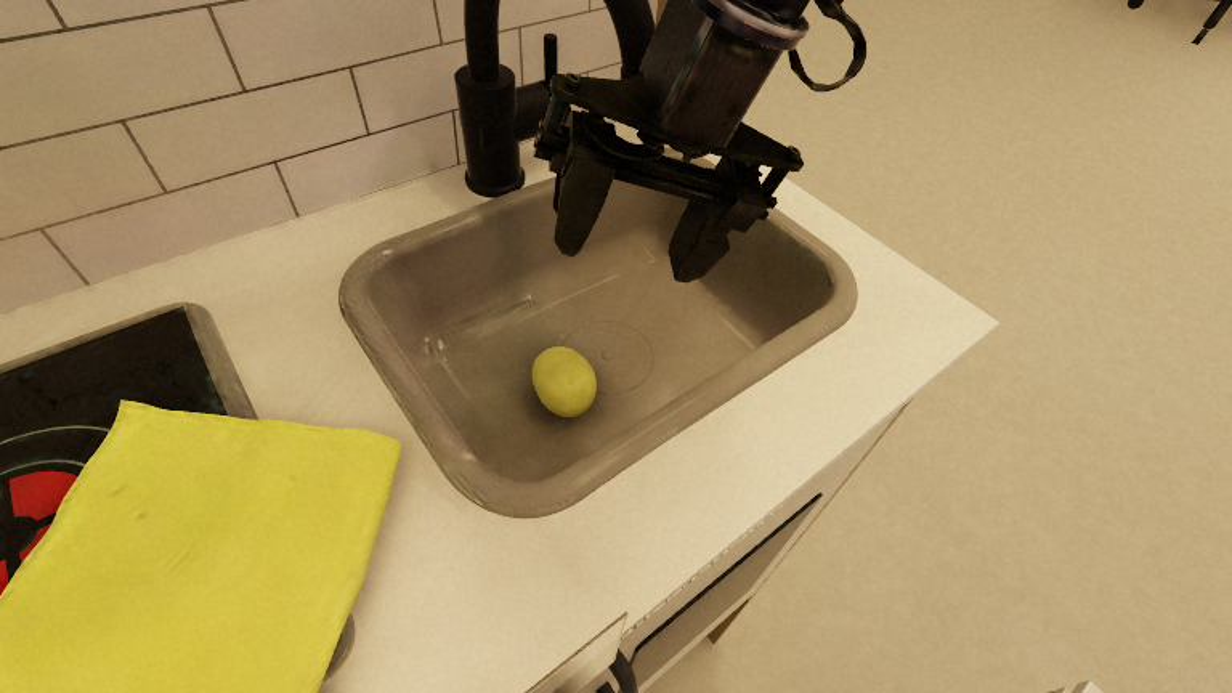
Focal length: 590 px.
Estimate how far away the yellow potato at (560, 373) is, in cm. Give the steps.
Physical size ≈ 4.0 cm
Endpoints: (548, 349), (580, 413)
Apparent size = √((580 − 548)² + (413 − 349)²) = 72 px
Depth = focal length × physical size / apparent size = 590 × 4.0 / 72 = 32.8 cm
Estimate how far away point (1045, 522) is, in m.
0.990
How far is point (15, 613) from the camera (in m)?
0.182
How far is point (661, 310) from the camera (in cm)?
39.2
